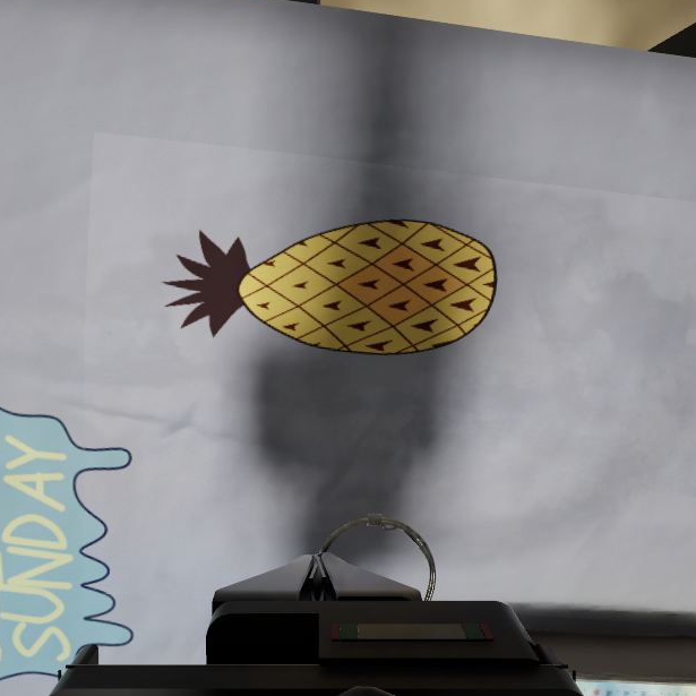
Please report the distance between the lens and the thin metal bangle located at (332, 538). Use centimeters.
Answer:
The thin metal bangle located at (332, 538) sits 19.5 cm from the camera.
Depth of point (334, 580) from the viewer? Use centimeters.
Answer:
Measured from the camera, point (334, 580) is 13.8 cm away.
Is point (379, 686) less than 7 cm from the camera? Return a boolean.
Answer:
False
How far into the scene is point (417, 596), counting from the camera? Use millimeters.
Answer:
Along the camera's viewing axis, point (417, 596) is 125 mm out.
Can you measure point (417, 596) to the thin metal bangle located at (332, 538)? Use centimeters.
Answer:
The estimated distance from the thin metal bangle located at (332, 538) to point (417, 596) is 7.5 cm.
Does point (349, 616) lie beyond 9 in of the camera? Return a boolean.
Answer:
False
